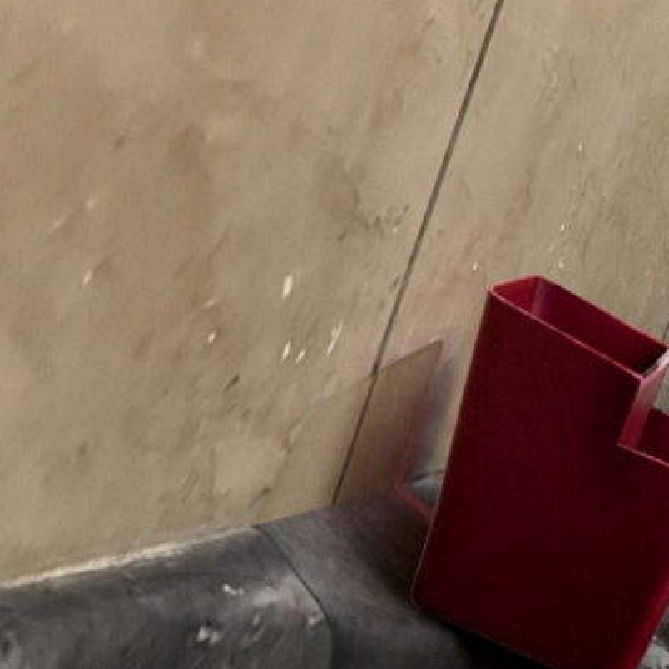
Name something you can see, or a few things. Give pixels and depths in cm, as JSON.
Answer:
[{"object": "dark red cutlery holder", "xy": [566, 488], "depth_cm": 45.8}]

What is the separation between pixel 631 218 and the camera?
2.191ft

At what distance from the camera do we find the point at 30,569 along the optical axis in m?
0.375

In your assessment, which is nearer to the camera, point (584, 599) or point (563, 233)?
point (584, 599)

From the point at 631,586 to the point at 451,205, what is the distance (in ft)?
0.519

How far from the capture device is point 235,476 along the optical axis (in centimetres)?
44.7

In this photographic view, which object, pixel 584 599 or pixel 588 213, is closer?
pixel 584 599

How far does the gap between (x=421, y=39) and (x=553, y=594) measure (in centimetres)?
20.1

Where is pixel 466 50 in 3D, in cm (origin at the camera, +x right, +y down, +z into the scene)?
(4.7, -10.0, 46.3)

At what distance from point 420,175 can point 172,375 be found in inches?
5.13

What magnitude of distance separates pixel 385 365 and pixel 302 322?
0.072 meters

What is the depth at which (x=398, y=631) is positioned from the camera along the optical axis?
1.559 ft

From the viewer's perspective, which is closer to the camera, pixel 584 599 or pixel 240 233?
pixel 240 233

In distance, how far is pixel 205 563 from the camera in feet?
1.421

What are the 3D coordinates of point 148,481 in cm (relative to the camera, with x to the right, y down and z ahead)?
(-5.8, 4.6, 40.6)

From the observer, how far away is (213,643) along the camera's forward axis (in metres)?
0.425

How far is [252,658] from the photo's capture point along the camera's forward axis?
44.0 cm

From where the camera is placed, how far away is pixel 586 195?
606mm
